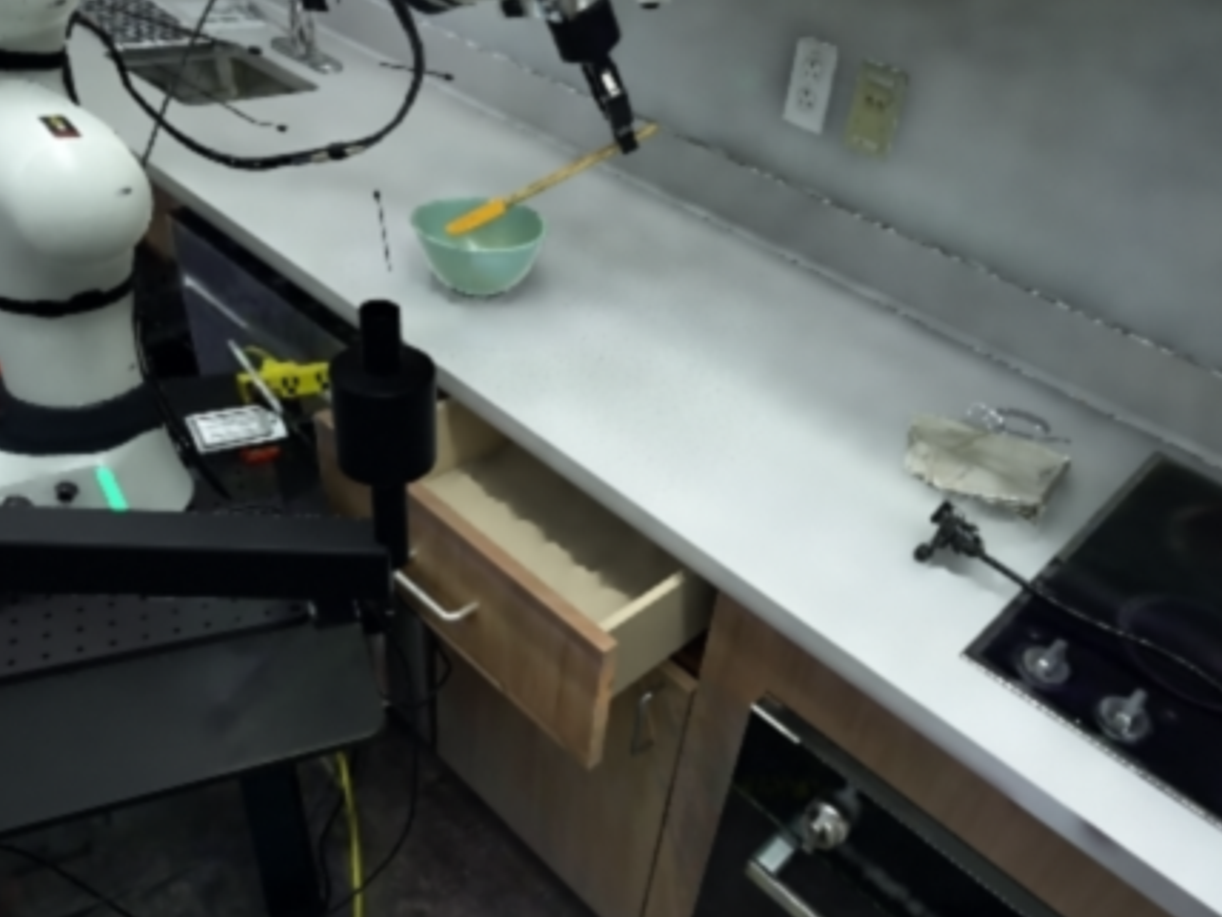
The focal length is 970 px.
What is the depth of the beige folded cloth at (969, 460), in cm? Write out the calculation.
Actual size ~ 16.8 cm
Opposite edges: (908, 439), (1053, 490)
Apparent size = sqrt((1053 - 908)**2 + (490 - 439)**2) = 154 px
Depth = focal length * actual size / apparent size = 970 * 16.8 / 154 = 105.8 cm
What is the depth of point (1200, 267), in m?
1.11
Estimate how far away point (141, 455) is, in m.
0.88
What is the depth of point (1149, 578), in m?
0.96
